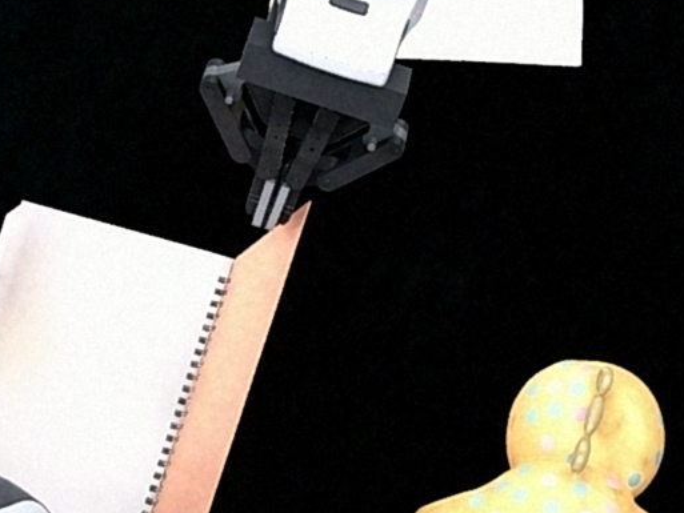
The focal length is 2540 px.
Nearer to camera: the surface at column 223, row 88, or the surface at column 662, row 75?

The surface at column 223, row 88

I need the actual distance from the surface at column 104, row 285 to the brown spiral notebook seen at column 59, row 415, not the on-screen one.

0.3 ft

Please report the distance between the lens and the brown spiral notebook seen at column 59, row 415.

5.3 ft

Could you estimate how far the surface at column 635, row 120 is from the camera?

5.5 ft

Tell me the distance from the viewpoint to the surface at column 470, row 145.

5.5 ft

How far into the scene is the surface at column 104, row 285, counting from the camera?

5.4 ft

